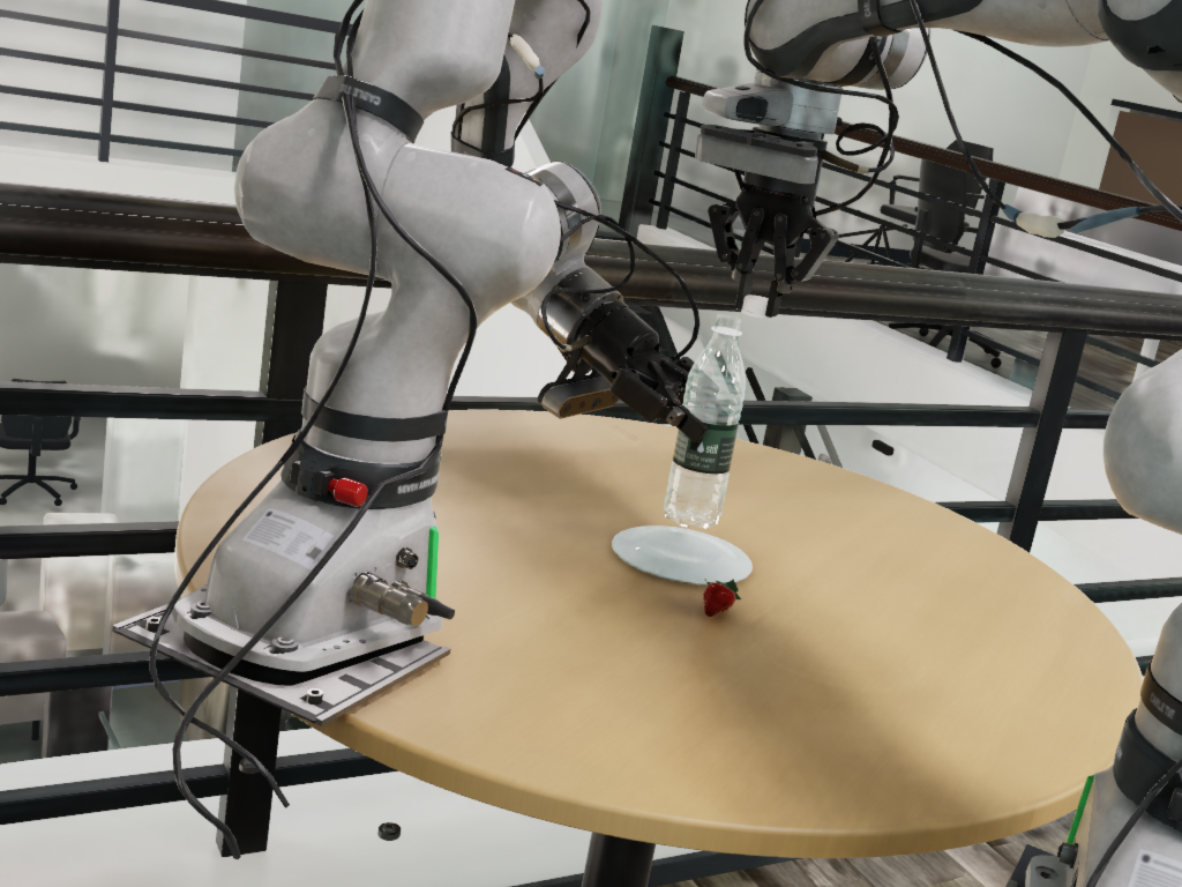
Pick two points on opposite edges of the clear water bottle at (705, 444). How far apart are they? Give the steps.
Physical span ≈ 22.7 cm
Opposite edges: (690, 526), (729, 315)
Span in the image = √((729 − 690)² + (526 − 315)²) = 215 px
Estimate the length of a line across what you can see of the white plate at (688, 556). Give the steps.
Physical span ≈ 15.6 cm
Opposite edges: (612, 541), (752, 569)
Span in the image = √((752 − 612)² + (569 − 541)²) = 143 px
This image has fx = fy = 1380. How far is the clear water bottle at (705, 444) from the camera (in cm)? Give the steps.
Depth = focal length × physical span ÷ span in the image = 1380 × 22.7 ÷ 215 = 145.7 cm
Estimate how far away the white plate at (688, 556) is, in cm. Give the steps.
Depth = focal length × physical span ÷ span in the image = 1380 × 15.6 ÷ 143 = 150.5 cm
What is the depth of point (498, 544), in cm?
143.6
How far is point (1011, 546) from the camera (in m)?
1.764
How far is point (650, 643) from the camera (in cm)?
128.1
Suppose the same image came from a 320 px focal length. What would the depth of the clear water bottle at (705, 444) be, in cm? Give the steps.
Depth = focal length × physical span ÷ span in the image = 320 × 22.7 ÷ 215 = 33.8 cm
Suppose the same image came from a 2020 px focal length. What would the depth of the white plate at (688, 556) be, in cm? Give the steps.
Depth = focal length × physical span ÷ span in the image = 2020 × 15.6 ÷ 143 = 220.4 cm
